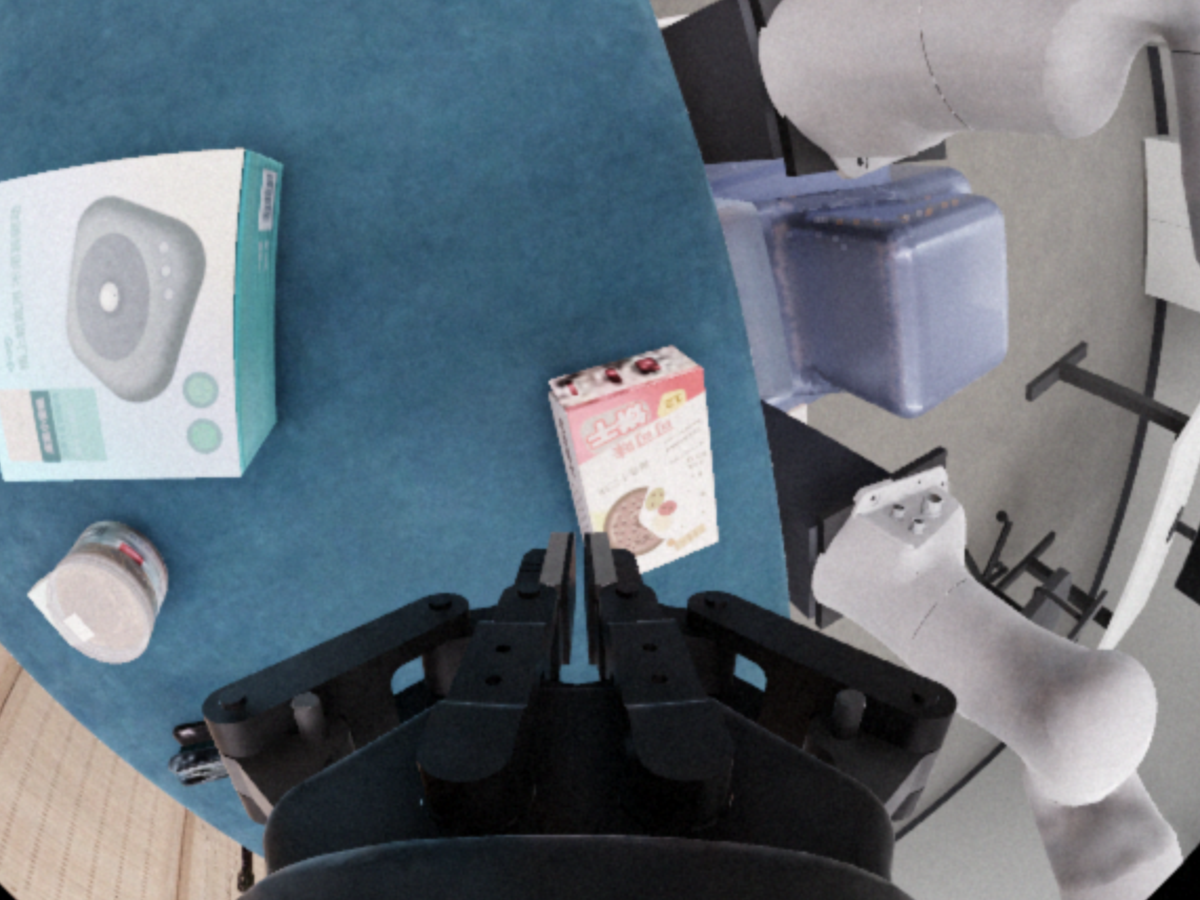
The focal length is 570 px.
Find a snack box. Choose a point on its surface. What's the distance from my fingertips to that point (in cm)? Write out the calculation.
Where the fingertips would meet: pixel (579, 573), depth ≈ 15.8 cm
Snack box: pixel (629, 486), depth ≈ 39.8 cm
Ahead = object depth − fingertip depth = 39.8 − 15.8 = 24.0 cm
Right of the fingertips ≈ 3.0 cm
Down from the fingertips ≈ -2.3 cm
Straight-line distance = √(ahead² + right² + down²) = √(24.0² + 3.0² + (-2.3)²) = 24.3 cm
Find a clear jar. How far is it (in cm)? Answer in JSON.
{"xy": [135, 558], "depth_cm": 29.8}
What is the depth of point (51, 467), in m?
0.211
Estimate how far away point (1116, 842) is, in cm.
23.4
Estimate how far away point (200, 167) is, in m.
0.190
